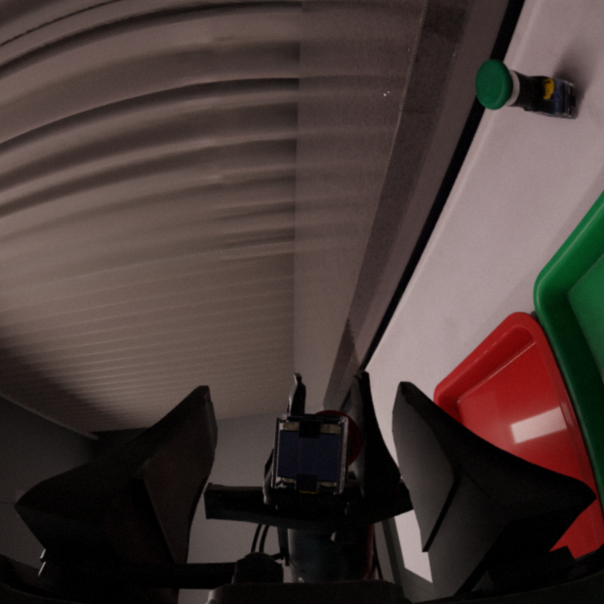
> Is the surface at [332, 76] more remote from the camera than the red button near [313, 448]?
Yes.
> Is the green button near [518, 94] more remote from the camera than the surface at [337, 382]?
No.
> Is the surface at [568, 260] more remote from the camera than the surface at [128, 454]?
Yes.
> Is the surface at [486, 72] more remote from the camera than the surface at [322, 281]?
No.
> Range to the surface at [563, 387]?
The distance from the camera to the surface at [563, 387] is 0.213 metres.
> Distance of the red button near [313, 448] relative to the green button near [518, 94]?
In the real scene, the green button near [518, 94] and the red button near [313, 448] are separated by 0.251 metres, point to point.
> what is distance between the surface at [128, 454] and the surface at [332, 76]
The actual distance between the surface at [128, 454] and the surface at [332, 76] is close to 0.602 metres.
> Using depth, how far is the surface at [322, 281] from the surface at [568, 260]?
A straight line from the surface at [322, 281] to the surface at [568, 260] would be 0.668 metres long.
